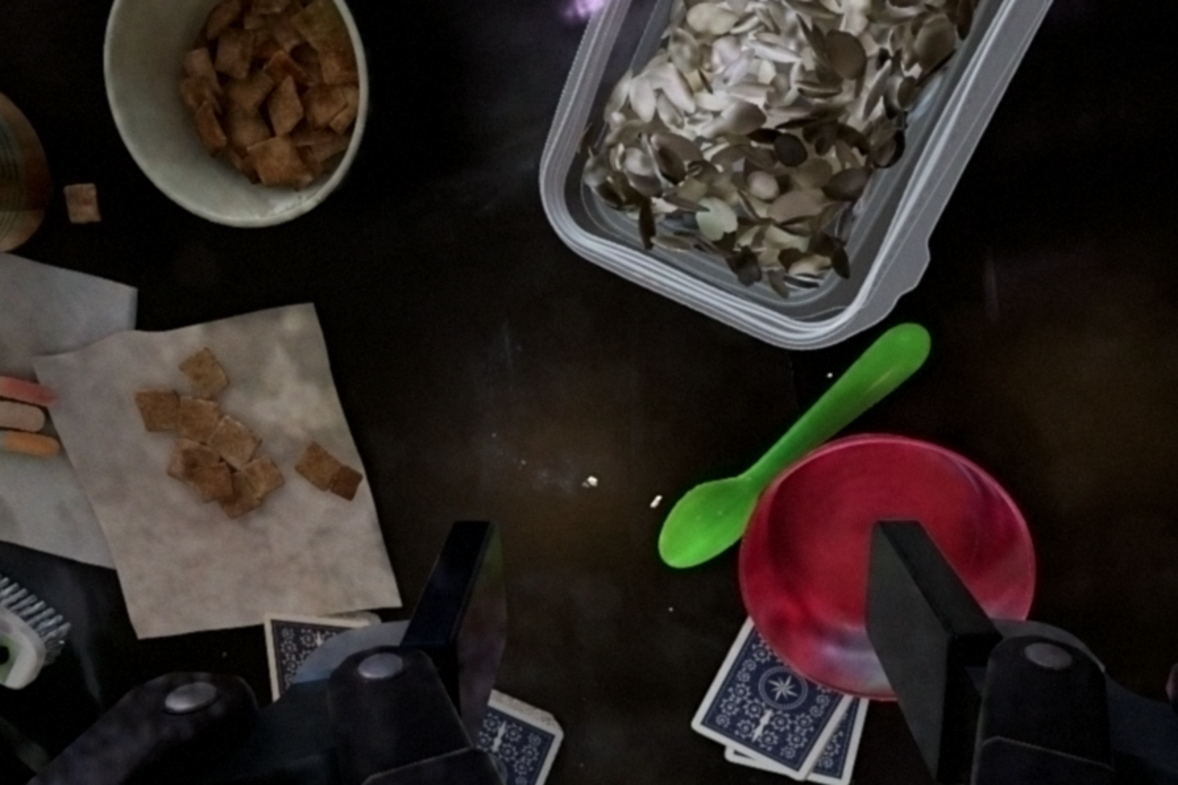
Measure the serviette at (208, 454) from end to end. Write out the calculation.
True size ~ 16.4 cm
Endpoints: (173, 330), (257, 624)
Size in the image = sqrt((257 - 173)**2 + (624 - 330)**2) = 306 px
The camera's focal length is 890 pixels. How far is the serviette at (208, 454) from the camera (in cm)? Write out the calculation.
Depth = focal length * true size / size in the image = 890 * 16.4 / 306 = 47.7 cm
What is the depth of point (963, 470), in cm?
39.4
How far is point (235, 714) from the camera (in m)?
0.091
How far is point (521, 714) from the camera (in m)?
0.473
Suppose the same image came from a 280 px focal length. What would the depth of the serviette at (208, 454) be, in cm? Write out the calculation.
Depth = focal length * true size / size in the image = 280 * 16.4 / 306 = 15.0 cm
